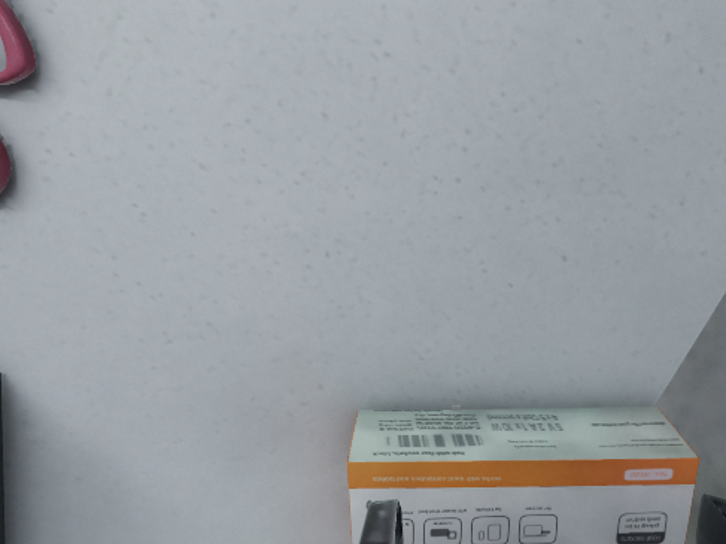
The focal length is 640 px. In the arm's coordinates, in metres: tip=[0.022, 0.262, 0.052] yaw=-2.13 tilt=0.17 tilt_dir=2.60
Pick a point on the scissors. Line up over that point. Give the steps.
Scissors: pixel (17, 52)
Going straight down, the gripper lands at: (497, 372)
Offset right in the image ≈ -0.159 m
Offset up in the image ≈ 0.115 m
Image right, in the arm's axes = (cos(yaw), sin(yaw)) = (cos(-2.13), sin(-2.13)) = (-0.531, -0.848)
Image up, in the arm's axes = (-sin(yaw), cos(yaw)) = (0.848, -0.531)
Move = offset right × image right + offset up × image up = -0.159 × (-0.531, -0.848) + 0.115 × (0.848, -0.531) = (0.182, 0.074) m
Goal = tip + move = (0.022, 0.262) + (0.182, 0.074) = (0.204, 0.336) m
Distance to move = √(0.182² + 0.074²) = 0.196 m
Lined up before moving (within 0.02 m)? 0.196 ≥ 0.02, so no
